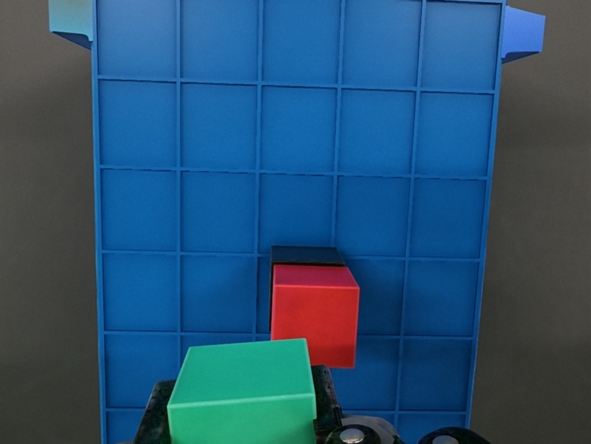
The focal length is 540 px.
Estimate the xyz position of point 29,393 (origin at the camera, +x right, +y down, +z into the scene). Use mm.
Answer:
(-223, 143, 452)

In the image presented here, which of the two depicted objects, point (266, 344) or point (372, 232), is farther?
point (372, 232)

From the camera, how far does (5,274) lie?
43.5 cm

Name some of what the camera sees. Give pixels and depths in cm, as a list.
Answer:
- black cube [323, 254]: 27.0 cm

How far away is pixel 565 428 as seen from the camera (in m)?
0.478

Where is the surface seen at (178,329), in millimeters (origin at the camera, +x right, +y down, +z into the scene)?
(-63, 58, 291)

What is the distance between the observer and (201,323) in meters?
0.294

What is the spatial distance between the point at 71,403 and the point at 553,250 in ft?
1.393

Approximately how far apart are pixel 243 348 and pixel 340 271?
0.097 meters

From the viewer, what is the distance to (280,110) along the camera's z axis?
0.277 metres

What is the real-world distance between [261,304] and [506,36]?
188 mm

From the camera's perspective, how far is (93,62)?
0.270 meters

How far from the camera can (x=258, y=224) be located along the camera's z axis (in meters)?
0.286

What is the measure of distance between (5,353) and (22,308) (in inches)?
1.65

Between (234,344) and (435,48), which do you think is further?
(435,48)

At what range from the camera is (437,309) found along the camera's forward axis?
29.8 cm

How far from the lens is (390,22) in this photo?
0.273 meters

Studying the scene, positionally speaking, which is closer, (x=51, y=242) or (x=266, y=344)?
(x=266, y=344)
